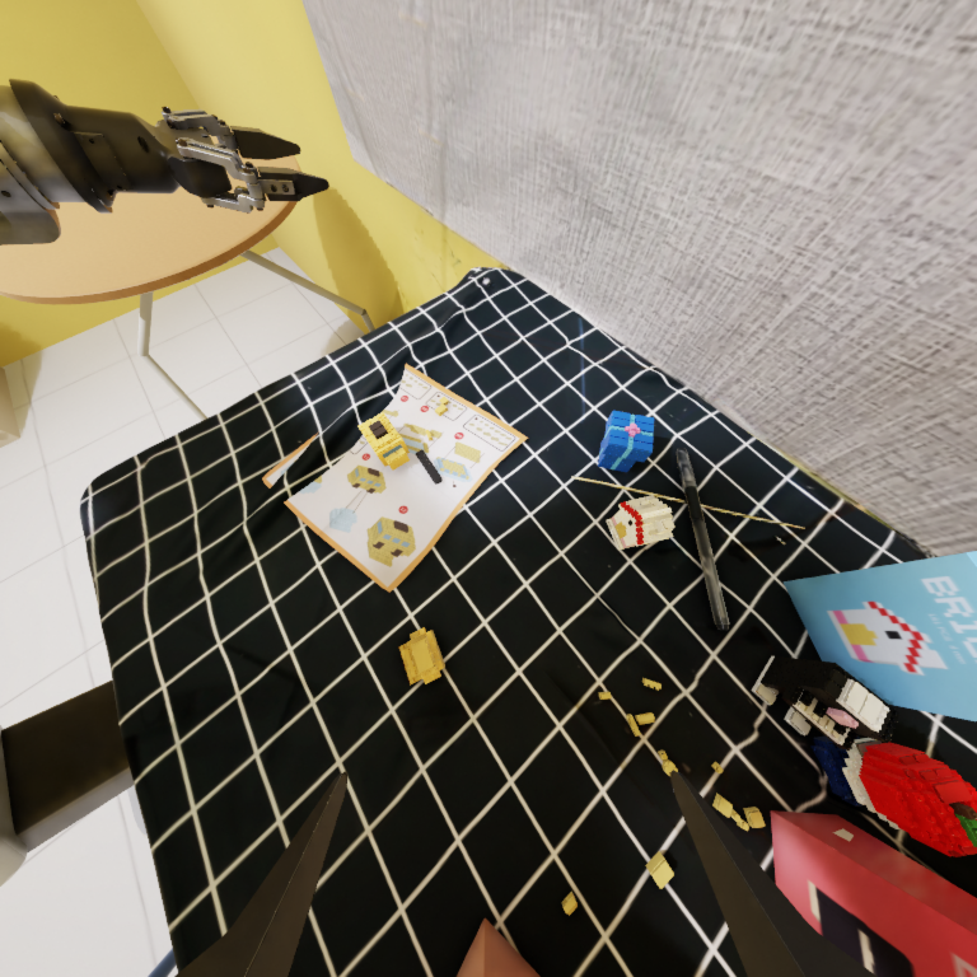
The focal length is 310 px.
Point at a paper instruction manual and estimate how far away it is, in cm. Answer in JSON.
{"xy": [368, 499], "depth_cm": 28.5}
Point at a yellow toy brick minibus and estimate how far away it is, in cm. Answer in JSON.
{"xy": [397, 457], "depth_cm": 28.4}
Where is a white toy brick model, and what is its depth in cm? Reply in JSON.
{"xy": [635, 519], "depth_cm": 23.1}
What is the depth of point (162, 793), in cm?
20.5
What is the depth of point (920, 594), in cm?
17.0
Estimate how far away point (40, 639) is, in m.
0.933
